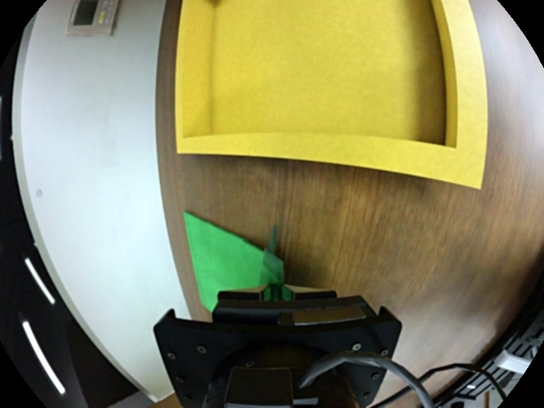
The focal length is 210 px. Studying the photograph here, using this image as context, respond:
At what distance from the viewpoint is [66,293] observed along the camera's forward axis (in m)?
0.34

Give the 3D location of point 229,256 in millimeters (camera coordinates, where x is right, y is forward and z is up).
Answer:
(-78, 366, -94)

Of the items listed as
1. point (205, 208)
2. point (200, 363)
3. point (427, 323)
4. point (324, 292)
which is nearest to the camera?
point (200, 363)

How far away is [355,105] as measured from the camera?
0.565 ft

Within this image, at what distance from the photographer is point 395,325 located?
6.4 centimetres

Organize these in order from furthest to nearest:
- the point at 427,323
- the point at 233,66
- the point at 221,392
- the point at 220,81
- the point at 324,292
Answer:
the point at 220,81 → the point at 233,66 → the point at 427,323 → the point at 324,292 → the point at 221,392

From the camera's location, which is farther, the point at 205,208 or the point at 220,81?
the point at 205,208

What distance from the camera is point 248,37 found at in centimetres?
21.9

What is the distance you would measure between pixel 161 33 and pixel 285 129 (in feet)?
1.61

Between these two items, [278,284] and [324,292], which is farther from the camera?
[278,284]

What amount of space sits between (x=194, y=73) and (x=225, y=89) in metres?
0.06

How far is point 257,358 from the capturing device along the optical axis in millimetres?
57

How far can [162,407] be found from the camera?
21.66 inches

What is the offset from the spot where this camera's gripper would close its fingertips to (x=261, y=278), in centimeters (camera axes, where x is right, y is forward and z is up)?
(-1.2, 1.3, 0.9)

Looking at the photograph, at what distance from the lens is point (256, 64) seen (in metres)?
0.23

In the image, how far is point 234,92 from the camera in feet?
0.85

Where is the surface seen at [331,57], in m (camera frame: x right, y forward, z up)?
(0.060, 0.169, 0.148)

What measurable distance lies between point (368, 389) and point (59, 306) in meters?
0.74

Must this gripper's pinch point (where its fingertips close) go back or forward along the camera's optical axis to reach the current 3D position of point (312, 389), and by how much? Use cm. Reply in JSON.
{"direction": "back", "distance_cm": 12.6}

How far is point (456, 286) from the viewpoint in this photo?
146mm

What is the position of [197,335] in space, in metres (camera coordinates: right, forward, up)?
(-0.028, 0.064, -0.049)

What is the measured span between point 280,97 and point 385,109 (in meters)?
0.12

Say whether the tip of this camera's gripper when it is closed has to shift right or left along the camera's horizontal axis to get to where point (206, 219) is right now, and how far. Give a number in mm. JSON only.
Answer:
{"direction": "left", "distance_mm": 130}

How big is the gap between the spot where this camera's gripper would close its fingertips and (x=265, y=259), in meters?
0.03

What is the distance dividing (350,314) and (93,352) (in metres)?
0.87

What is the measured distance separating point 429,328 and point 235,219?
0.32 metres
